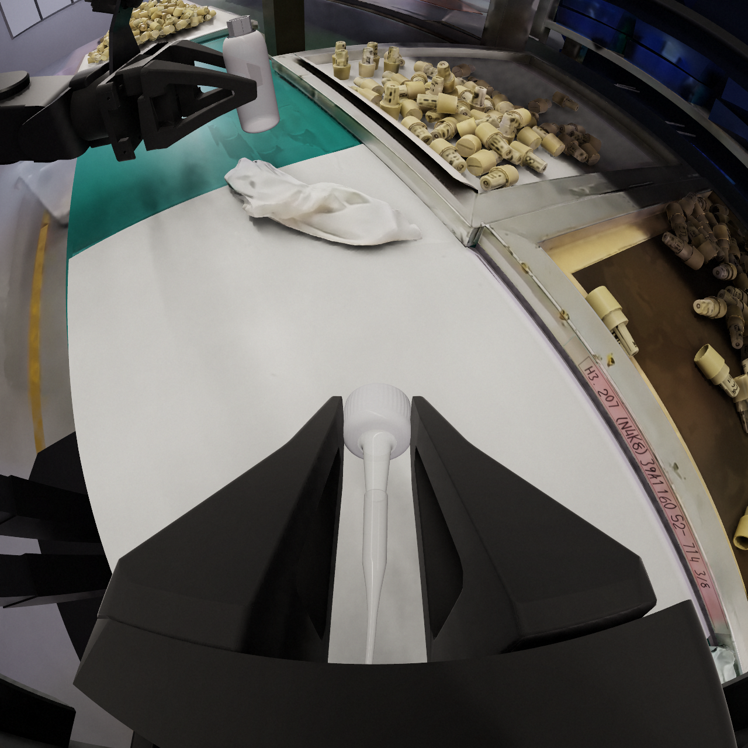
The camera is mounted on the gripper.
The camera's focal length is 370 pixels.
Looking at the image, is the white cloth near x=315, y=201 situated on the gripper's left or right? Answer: Easy: left.
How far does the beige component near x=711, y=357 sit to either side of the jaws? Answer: Maybe 263 millimeters to the right.
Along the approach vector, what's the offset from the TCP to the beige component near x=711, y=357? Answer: About 95 millimeters along the axis.
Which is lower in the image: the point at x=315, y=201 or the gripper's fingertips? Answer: The gripper's fingertips are lower in the image.
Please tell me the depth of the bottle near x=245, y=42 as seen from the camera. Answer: About 160 millimeters.
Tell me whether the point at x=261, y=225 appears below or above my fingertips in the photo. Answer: In the photo, the point at x=261, y=225 is above the fingertips.
